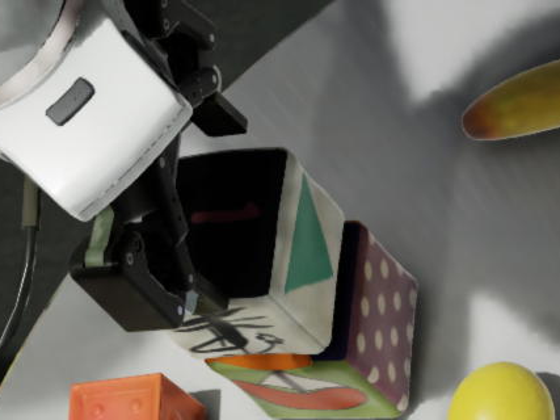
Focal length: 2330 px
1. Distance between the point at [259, 290] and the point at [356, 37] please
(in meters) No need to be exact. Leave out the unit.
0.3
2. I'm trying to figure out if the point at [46, 108] or the point at [514, 80] is closer to the camera. Which?
point at [46, 108]
3. Of the point at [259, 290] and the point at [87, 365], which sits deeper in the scene?
point at [87, 365]
